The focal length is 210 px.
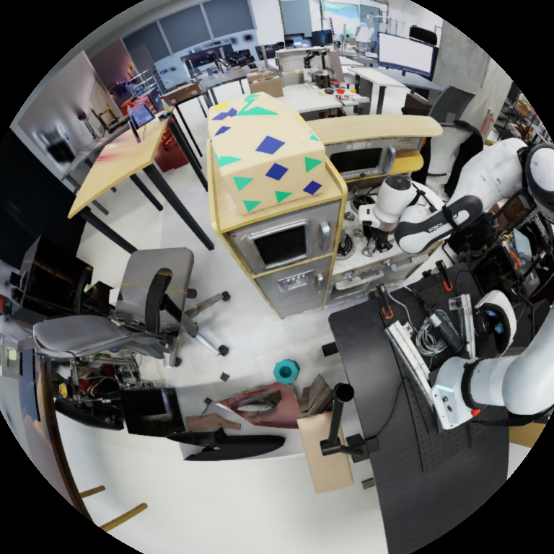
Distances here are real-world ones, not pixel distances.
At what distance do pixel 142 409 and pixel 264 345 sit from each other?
1.150 m

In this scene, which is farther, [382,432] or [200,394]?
[200,394]

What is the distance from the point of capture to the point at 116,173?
2.591 ft

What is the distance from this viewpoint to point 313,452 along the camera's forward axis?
0.472 metres

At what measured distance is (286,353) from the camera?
125.0 centimetres

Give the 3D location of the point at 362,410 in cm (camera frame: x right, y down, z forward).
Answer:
(24.4, 37.9, 48.7)

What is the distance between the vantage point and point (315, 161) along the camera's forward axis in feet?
1.033

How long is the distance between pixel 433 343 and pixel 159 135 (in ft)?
5.006

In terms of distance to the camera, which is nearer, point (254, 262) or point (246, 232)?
point (246, 232)

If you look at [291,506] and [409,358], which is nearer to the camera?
[409,358]

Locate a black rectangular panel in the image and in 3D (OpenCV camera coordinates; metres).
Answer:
[143, 415], at (-1.047, 1.081, 1.174)

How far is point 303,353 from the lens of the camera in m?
1.233

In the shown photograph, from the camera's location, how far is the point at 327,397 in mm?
493

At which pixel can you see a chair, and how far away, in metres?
(166,277), 0.704 metres

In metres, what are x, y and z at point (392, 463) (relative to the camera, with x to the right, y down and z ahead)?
(0.352, 0.567, 0.394)

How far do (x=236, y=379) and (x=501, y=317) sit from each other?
4.495ft

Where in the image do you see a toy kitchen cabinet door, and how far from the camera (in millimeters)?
(290, 291), 868 millimeters

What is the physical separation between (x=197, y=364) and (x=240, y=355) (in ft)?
1.071

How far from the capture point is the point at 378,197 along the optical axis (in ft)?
1.680

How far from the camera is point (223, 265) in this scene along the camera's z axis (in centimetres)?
154.5
